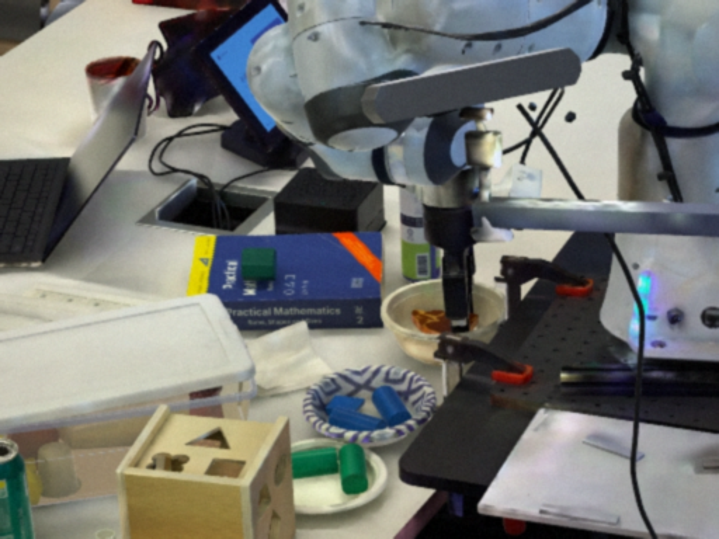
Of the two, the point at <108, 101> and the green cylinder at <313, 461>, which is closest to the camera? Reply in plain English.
It looks like the green cylinder at <313, 461> is nearer.
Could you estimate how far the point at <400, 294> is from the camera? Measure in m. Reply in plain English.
Depth: 2.85 m.
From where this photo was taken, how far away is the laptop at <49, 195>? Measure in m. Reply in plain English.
That's 3.26 m.
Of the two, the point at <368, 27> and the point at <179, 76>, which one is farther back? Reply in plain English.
I'd go with the point at <179, 76>.
